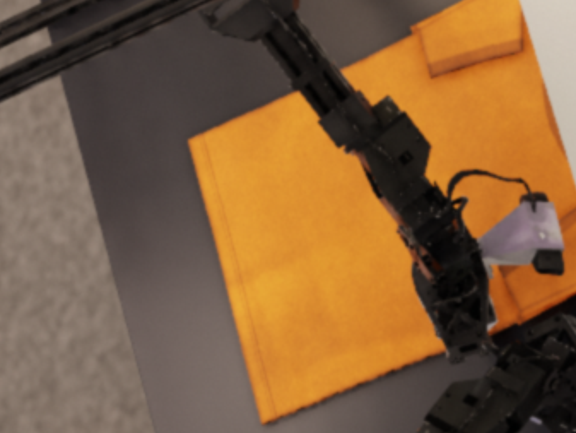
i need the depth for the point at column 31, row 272 17.8 ft
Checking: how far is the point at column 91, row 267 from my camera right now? 17.7 ft
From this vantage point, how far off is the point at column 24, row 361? 17.7 ft
